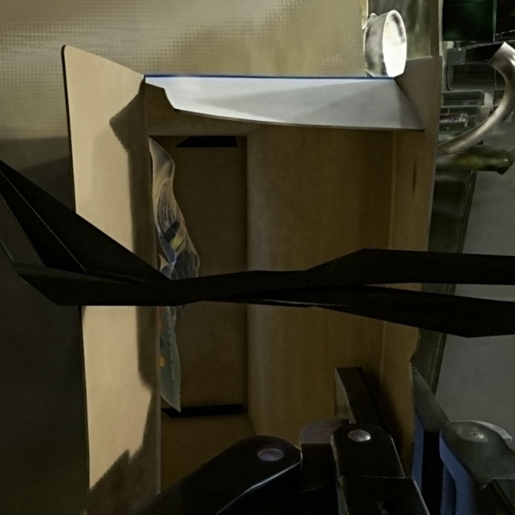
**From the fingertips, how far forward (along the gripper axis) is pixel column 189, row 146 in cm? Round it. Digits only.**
20

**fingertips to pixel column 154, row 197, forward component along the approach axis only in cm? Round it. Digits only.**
13

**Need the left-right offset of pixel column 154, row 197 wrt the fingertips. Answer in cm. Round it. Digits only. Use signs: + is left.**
8

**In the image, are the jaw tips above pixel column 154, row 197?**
no

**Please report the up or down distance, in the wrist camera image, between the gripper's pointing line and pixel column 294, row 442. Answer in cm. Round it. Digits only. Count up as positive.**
-5

